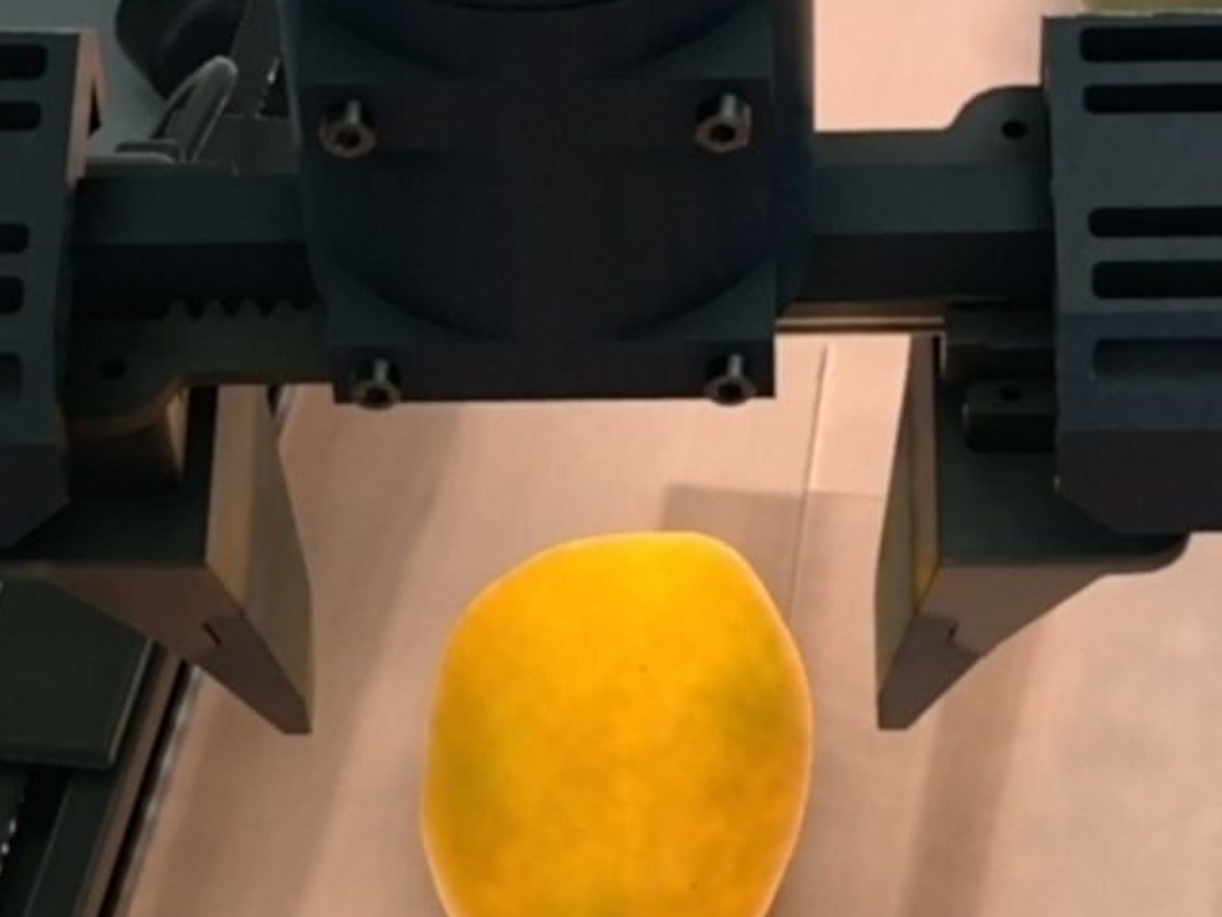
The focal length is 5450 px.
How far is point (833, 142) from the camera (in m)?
0.620
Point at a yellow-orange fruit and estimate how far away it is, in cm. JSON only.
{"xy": [595, 693], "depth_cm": 66.6}
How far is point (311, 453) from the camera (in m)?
0.775
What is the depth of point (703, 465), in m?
0.769
